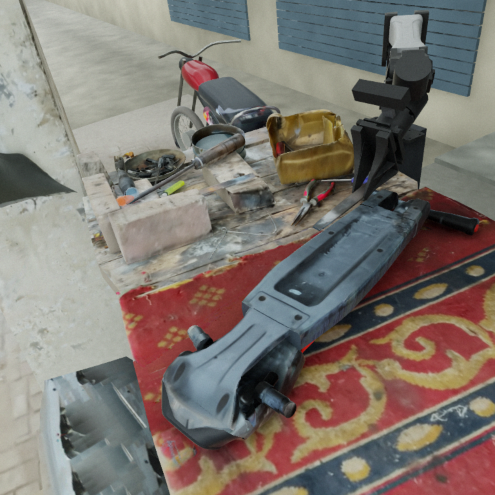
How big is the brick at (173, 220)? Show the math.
Physical size ≈ 19.9 cm
Opposite edges: (116, 239), (207, 210)
Size in the image = sqrt((207 - 116)^2 + (239 - 210)^2) = 96 px
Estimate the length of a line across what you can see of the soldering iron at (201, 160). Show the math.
Physical size ≈ 33.3 cm
Opposite edges: (133, 199), (244, 137)
Size in the image = sqrt((244 - 133)^2 + (199 - 137)^2) = 127 px
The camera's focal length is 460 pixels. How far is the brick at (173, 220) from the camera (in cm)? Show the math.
Depth = focal length * physical size / size in the image = 460 * 19.9 / 96 = 95.4 cm
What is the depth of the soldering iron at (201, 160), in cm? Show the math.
Depth = focal length * physical size / size in the image = 460 * 33.3 / 127 = 120.6 cm
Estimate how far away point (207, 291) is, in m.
0.87
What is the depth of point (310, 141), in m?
1.34
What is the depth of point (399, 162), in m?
0.81
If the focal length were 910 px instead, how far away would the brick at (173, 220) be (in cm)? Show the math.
Depth = focal length * physical size / size in the image = 910 * 19.9 / 96 = 188.6 cm
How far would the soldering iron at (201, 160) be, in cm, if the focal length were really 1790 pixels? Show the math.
Depth = focal length * physical size / size in the image = 1790 * 33.3 / 127 = 469.3 cm
